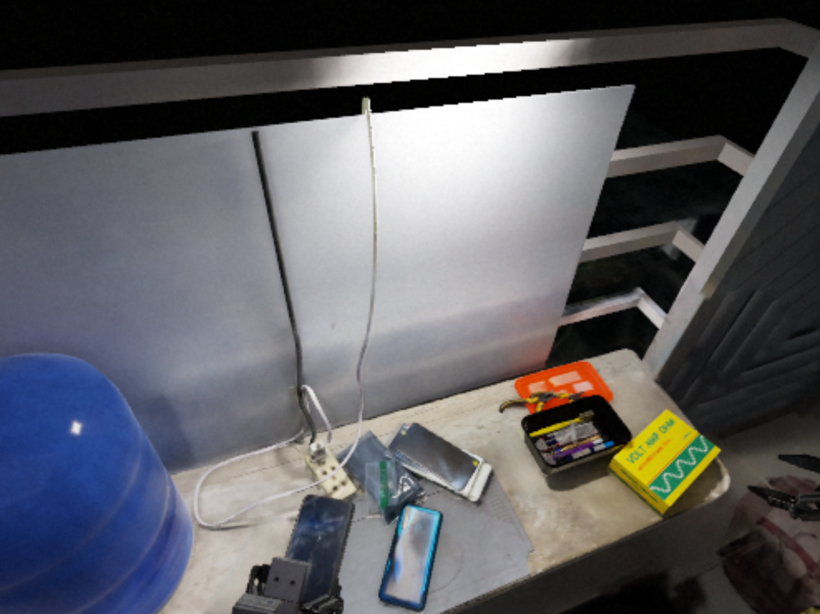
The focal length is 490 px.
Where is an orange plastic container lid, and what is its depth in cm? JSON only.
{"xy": [561, 384], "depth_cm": 110.4}
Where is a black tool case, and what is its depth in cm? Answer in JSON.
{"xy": [606, 423], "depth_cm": 100.3}
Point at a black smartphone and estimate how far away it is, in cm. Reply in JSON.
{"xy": [440, 453], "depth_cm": 93.9}
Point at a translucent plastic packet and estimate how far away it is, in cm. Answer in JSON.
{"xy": [392, 478], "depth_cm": 90.2}
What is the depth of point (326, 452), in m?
0.938
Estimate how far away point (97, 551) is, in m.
0.576
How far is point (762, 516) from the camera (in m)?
1.488
